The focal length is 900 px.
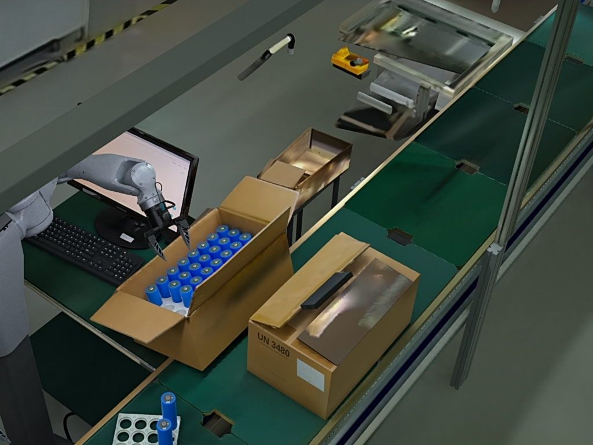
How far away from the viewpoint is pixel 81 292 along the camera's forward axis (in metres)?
2.987

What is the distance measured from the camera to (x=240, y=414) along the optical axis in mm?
2628

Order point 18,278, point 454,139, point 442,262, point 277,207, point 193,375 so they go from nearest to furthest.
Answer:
point 18,278 < point 193,375 < point 277,207 < point 442,262 < point 454,139

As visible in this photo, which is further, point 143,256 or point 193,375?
point 143,256

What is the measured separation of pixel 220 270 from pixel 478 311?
124.3 centimetres

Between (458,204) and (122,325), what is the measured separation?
138.8cm

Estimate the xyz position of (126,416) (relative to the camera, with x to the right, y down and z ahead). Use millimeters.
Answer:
(-488, 556, 2584)

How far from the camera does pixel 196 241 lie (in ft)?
9.726

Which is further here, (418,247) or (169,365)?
(418,247)

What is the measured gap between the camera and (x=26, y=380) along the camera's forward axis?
2807 mm

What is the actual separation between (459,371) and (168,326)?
153.3 centimetres

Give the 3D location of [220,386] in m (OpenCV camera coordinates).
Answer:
(-0.228, 0.490, 2.697)

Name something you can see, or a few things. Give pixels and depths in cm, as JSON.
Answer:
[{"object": "white battery holder tray", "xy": [131, 416], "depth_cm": 258.5}, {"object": "brown cardboard box", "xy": [341, 313], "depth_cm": 261.4}]

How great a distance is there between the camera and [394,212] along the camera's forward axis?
10.781 ft

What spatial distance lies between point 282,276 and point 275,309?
319 millimetres

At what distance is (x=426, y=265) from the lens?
3.102 meters

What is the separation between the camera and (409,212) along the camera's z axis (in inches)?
129.52

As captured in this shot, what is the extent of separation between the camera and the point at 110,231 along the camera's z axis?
318.2 centimetres
